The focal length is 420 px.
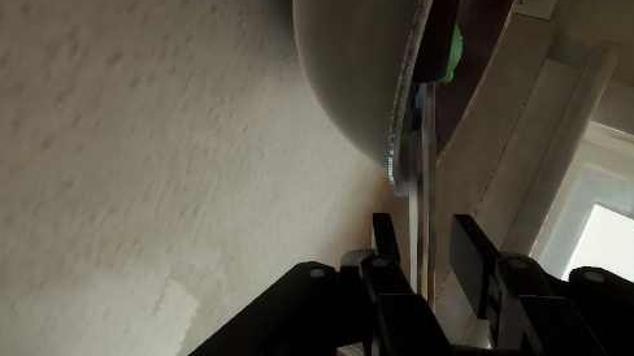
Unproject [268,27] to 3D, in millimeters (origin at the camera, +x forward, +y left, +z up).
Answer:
(180, 22, 67)

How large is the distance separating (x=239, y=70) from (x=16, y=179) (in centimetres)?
9.0

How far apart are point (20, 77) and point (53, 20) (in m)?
0.017

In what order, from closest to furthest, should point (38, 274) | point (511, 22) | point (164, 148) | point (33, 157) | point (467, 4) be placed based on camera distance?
point (33, 157) → point (38, 274) → point (164, 148) → point (467, 4) → point (511, 22)

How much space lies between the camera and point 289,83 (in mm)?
216

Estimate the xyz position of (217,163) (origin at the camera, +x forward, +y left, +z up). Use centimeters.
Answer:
(19.4, 4.6, 0.8)

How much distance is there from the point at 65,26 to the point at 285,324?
95 millimetres

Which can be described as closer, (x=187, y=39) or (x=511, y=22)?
(x=187, y=39)

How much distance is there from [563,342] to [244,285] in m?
0.219

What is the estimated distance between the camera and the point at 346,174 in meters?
0.363

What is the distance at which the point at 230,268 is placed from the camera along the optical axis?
9.91 inches

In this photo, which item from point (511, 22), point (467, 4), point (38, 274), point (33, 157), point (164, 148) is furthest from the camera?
point (511, 22)

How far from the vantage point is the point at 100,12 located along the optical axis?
114 mm

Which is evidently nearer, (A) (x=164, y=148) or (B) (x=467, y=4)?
(A) (x=164, y=148)

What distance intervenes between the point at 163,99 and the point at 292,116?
0.316 ft

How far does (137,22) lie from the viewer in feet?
0.411

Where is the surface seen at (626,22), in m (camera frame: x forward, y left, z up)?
(0.466, -0.369, 0.185)

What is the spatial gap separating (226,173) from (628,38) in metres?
0.514

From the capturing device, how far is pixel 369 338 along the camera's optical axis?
125mm

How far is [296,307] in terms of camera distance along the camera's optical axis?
107 mm

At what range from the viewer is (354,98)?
0.146 meters

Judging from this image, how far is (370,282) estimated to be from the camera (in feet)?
0.376

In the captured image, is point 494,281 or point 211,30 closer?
point 494,281
